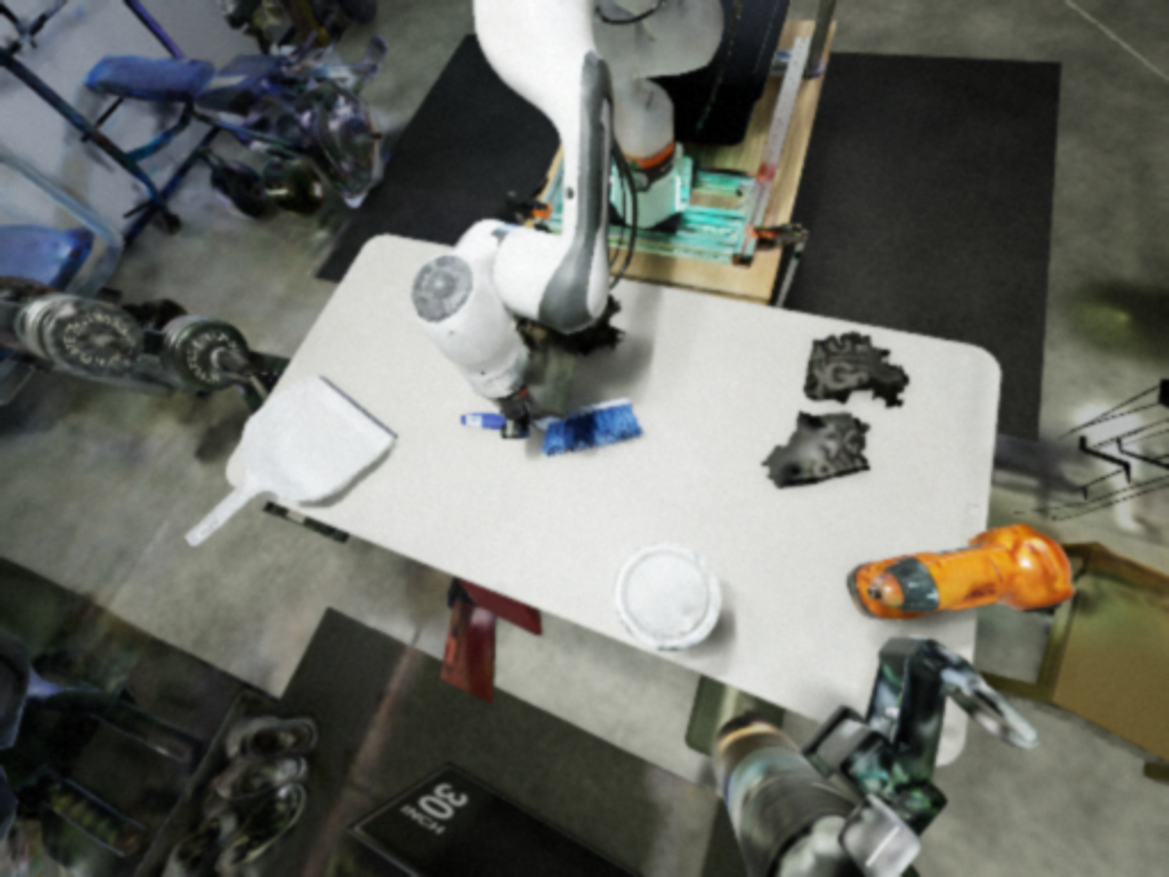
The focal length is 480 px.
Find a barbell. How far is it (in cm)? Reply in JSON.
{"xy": [85, 314], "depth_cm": 80.8}
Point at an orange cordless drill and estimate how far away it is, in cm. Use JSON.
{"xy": [887, 590], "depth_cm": 43.5}
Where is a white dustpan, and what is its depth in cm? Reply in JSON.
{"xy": [300, 425], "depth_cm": 89.4}
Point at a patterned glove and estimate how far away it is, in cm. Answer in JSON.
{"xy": [827, 382], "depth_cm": 75.6}
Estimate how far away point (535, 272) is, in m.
0.50
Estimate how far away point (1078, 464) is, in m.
1.45
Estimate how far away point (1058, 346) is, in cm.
159.0
